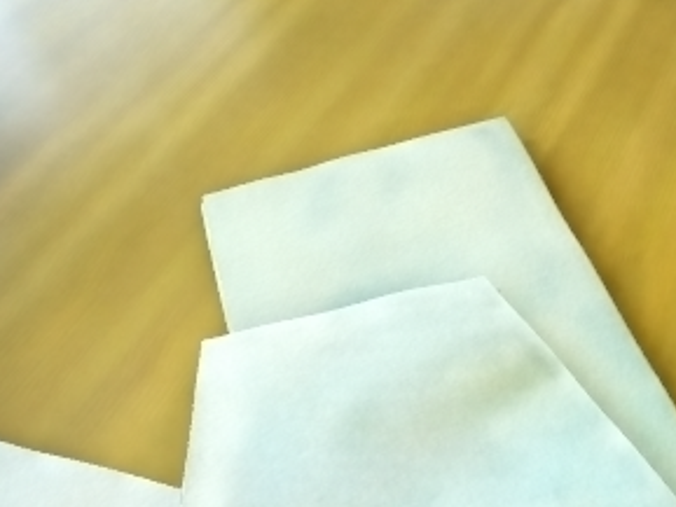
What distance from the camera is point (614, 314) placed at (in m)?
0.299

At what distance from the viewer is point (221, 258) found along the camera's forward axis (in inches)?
13.63

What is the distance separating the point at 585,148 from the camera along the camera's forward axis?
0.368 m

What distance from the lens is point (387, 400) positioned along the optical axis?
26.6cm

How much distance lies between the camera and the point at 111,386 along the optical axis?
0.323 m

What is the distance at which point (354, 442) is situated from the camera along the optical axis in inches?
9.92

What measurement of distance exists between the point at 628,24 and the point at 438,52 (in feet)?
0.264

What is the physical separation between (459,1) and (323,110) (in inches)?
3.64

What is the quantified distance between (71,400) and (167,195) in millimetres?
93

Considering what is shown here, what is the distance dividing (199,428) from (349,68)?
21.1cm

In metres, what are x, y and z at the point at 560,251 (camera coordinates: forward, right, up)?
(0.320, 0.070, 0.001)

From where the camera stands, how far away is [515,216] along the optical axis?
0.336 metres

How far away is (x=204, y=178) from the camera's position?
38.8 cm

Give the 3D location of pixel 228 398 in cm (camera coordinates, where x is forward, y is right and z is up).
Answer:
(26.7, -2.8, -3.7)

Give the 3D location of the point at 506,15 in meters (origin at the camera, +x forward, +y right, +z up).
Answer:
(0.438, 0.073, 0.103)

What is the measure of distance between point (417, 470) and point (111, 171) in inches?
8.12

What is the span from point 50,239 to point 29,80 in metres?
0.108

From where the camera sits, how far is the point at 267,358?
283 millimetres
